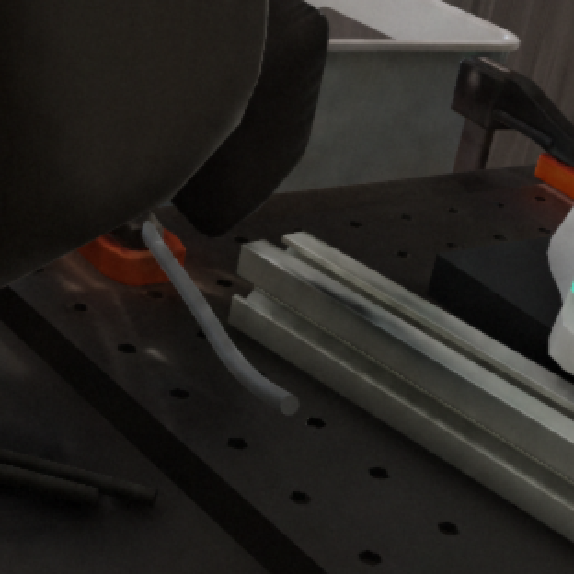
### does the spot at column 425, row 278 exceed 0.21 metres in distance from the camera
Yes.

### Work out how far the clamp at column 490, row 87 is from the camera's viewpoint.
0.571 metres.

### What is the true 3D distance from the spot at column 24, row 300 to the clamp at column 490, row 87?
0.274 metres.

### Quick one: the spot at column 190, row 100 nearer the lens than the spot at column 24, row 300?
Yes.

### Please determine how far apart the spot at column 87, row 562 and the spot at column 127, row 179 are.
0.141 metres.

